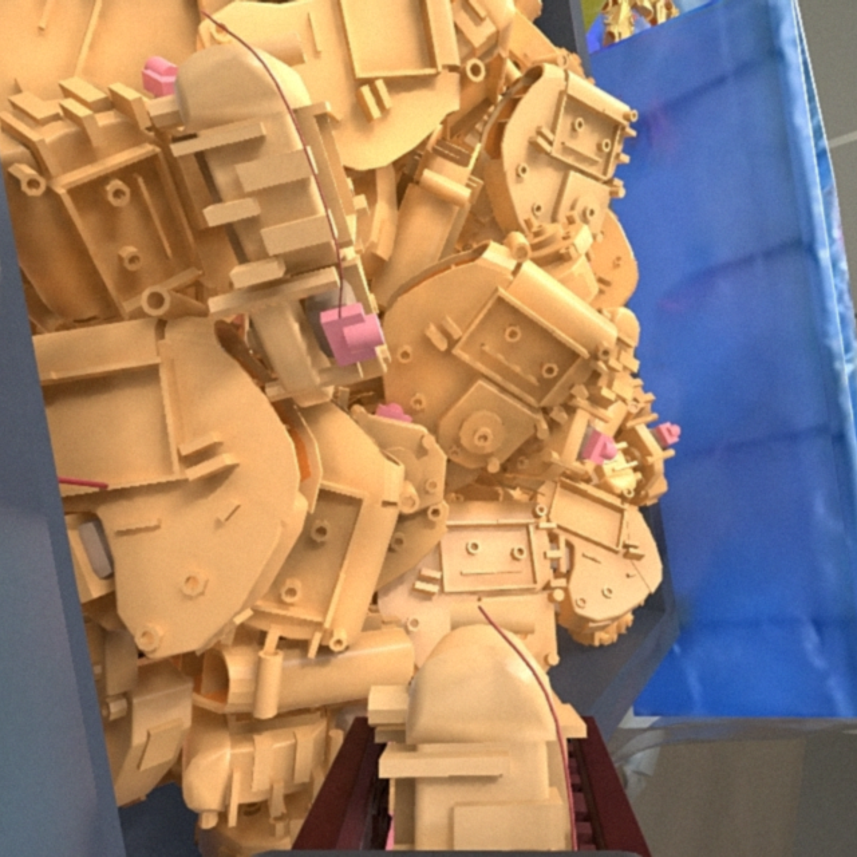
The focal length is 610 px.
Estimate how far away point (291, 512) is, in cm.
13.9
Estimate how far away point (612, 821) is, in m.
0.083
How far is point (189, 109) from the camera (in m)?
0.108
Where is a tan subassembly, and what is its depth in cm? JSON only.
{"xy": [463, 793], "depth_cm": 7.7}
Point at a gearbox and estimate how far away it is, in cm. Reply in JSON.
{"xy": [473, 360], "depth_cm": 21.6}
